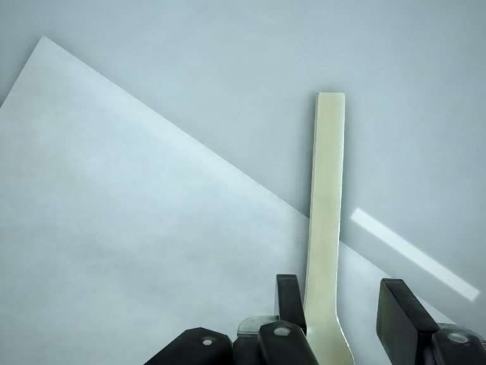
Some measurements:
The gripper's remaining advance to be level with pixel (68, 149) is 3.9cm.
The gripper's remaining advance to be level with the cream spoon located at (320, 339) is 3.4cm.
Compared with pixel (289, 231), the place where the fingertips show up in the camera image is lower.
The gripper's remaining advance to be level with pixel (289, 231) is 3.9cm.
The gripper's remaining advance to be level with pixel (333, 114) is 3.9cm.
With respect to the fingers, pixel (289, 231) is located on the left.
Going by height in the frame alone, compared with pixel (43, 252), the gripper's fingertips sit lower.
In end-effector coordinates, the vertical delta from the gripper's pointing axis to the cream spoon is 3.5cm down.
